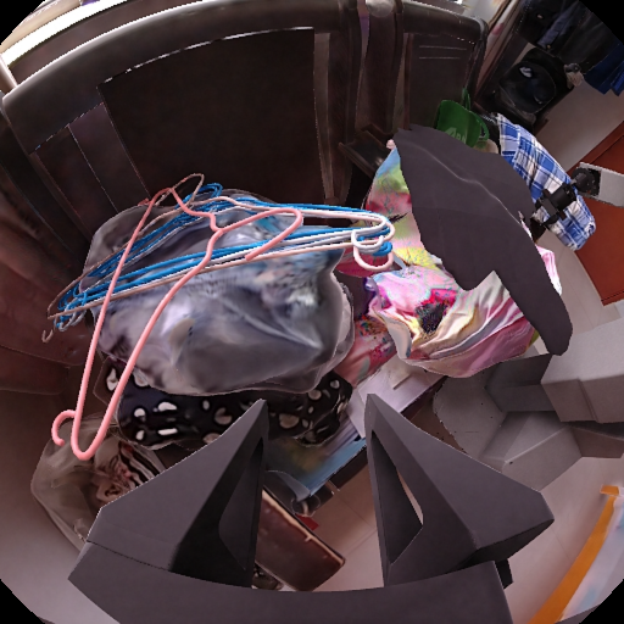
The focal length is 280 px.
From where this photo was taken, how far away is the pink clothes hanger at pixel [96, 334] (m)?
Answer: 0.191 m from the camera.
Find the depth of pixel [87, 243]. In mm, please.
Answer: Depth: 318 mm.
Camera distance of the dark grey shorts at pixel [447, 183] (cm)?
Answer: 41.5 cm.
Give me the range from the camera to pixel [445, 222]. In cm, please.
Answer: Around 39.0 cm.
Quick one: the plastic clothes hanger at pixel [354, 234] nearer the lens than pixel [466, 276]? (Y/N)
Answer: Y
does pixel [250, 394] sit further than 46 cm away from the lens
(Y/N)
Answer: N
